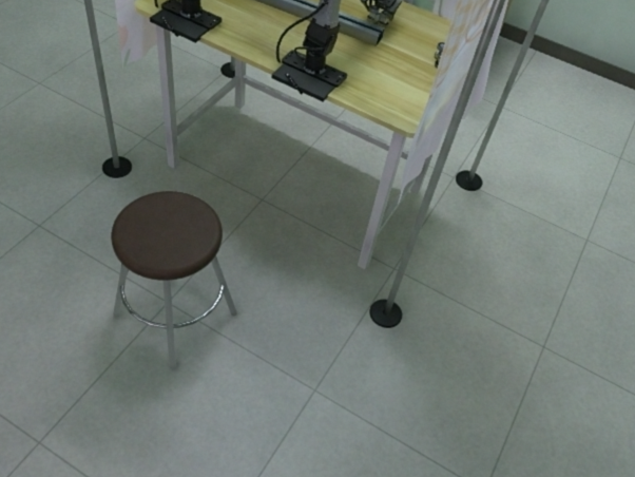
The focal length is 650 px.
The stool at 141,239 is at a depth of 1.84 metres.
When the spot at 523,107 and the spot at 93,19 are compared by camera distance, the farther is the spot at 523,107.
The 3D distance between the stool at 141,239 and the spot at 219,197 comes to 0.78 metres.
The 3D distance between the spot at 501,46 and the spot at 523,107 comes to 0.50 metres.
